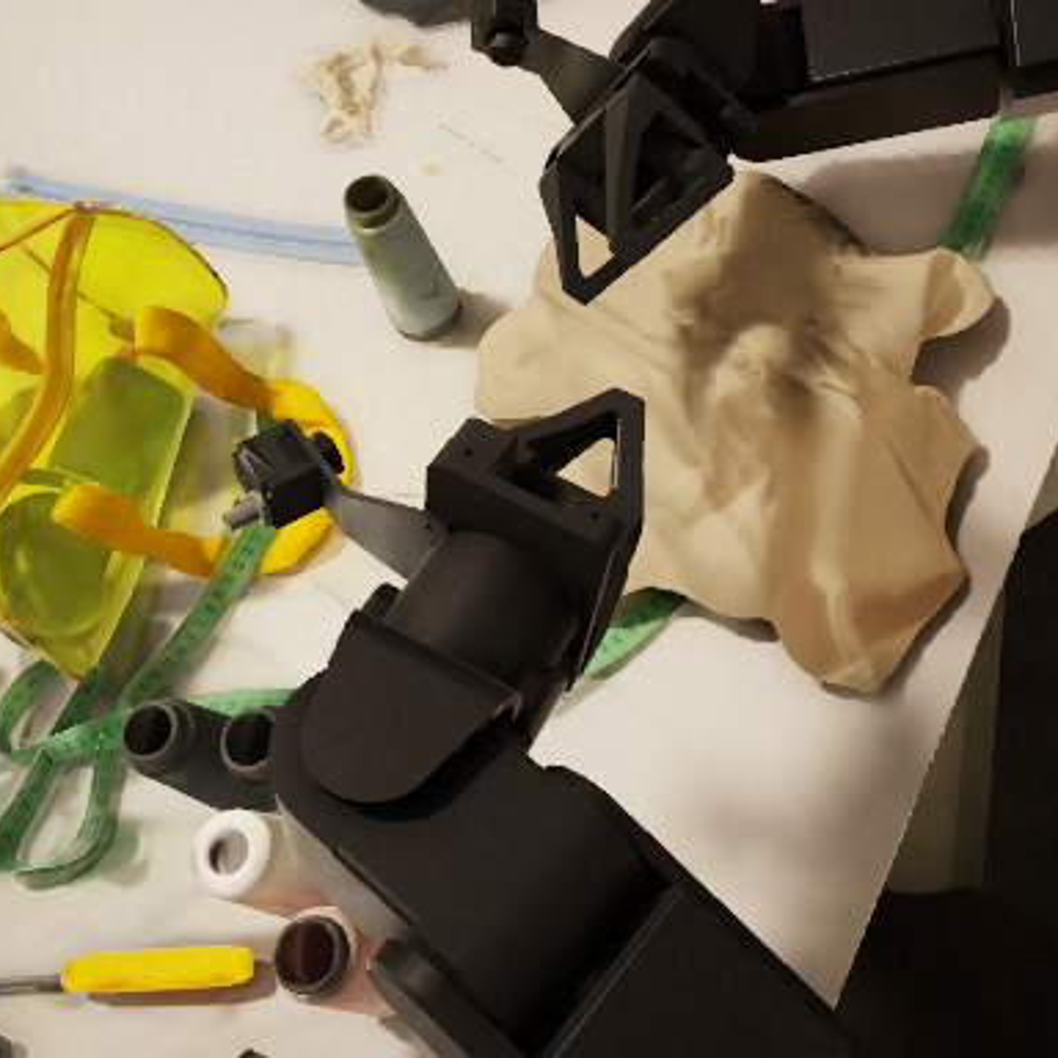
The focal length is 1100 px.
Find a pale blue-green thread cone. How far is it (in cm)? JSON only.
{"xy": [406, 285], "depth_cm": 67.6}
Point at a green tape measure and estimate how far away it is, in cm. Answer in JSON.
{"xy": [221, 590], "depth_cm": 66.7}
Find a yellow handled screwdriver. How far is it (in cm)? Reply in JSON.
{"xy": [166, 962], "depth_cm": 57.1}
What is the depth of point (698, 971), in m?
0.30
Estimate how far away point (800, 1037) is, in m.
0.30
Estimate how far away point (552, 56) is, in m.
0.54
